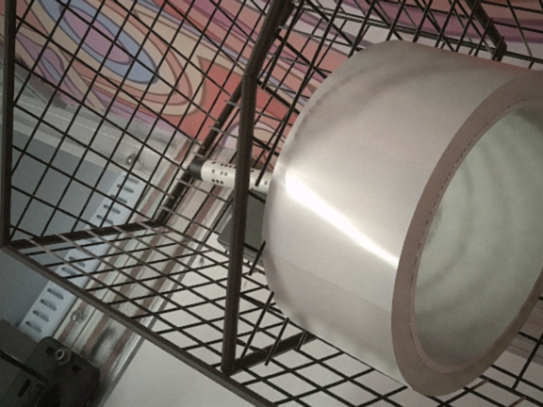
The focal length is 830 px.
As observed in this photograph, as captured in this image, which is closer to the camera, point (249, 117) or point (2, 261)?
point (249, 117)

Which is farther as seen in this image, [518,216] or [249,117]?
[518,216]

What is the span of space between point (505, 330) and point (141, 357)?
438mm

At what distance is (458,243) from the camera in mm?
275

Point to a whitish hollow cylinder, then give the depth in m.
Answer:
(423, 286), 0.272 m

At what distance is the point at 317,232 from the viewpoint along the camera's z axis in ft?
0.69

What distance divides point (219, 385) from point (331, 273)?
0.41m

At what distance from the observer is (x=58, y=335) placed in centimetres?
70.2

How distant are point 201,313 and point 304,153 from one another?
0.44m

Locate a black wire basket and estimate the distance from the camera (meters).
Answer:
[234,268], 0.225 meters

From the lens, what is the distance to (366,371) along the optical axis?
25.4 centimetres

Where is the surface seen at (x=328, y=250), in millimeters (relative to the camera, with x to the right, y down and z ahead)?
(14, 12, 209)

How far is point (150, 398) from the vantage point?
624 millimetres

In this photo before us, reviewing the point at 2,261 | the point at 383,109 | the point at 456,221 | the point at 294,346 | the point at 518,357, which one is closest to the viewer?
the point at 383,109

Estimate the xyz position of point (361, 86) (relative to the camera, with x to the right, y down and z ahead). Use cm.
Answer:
(2.4, -3.1, 21.7)

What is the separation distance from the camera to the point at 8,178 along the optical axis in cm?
29.5

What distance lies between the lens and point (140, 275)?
69.3 centimetres

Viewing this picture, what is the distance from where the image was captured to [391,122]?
0.20m

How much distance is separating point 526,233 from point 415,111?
0.263ft
